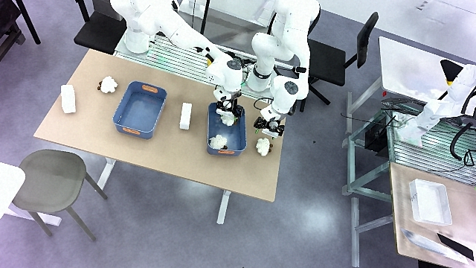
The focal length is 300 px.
[INFO] the blue basket at x=143, y=109 est. width (m): 0.20
[INFO] distance the white plush toy at x=108, y=83 to the tall grey stool at x=51, y=184 (m): 0.58
[INFO] depth at the tall grey stool at x=51, y=184 (m): 1.49
[INFO] the white rectangular block at x=70, y=93 depth (m): 1.48
